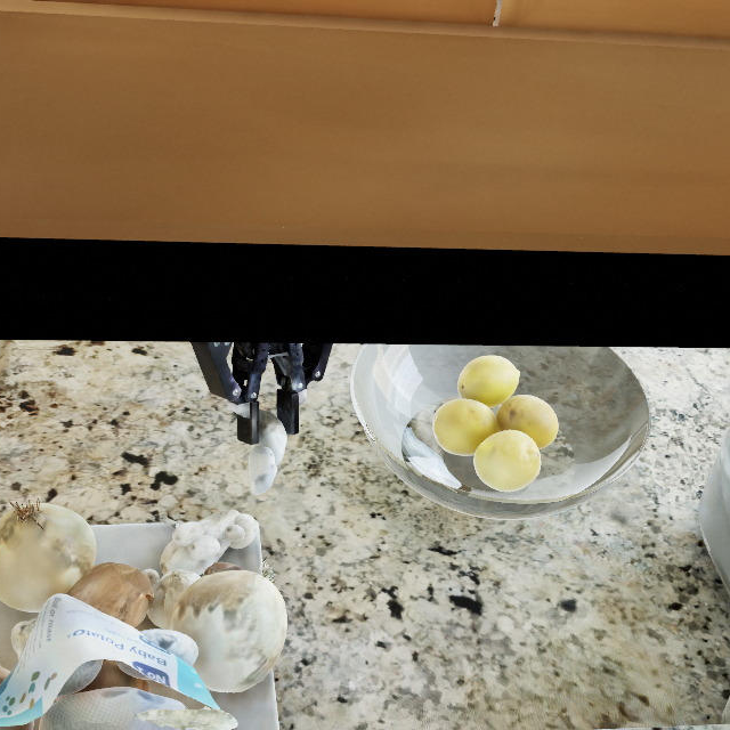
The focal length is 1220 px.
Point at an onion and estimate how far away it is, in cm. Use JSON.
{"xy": [216, 613], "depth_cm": 94.0}
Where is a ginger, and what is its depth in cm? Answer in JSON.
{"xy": [270, 456], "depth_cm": 101.7}
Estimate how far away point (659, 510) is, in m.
1.231
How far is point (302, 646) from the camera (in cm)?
105.1
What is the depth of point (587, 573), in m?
1.153
